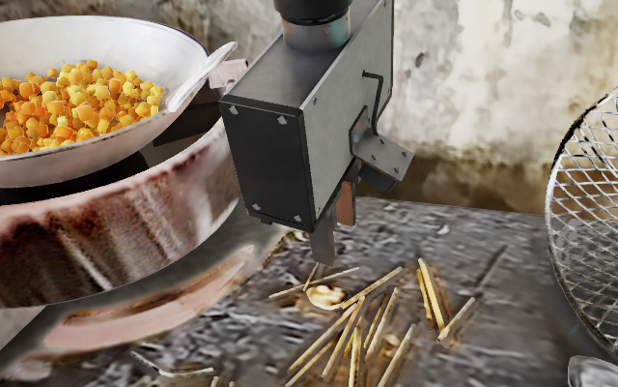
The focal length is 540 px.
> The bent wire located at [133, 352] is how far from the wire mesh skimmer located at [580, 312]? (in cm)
34.6 cm.
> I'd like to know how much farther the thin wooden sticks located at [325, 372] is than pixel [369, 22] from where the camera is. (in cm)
7.8 cm.
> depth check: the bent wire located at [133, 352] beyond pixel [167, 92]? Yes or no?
No.
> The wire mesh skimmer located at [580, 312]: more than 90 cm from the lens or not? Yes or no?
No.
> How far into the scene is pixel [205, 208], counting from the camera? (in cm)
39.8 cm.
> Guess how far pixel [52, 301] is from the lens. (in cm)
35.3 cm.
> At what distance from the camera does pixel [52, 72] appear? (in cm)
50.9 cm.
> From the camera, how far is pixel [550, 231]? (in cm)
45.7 cm.
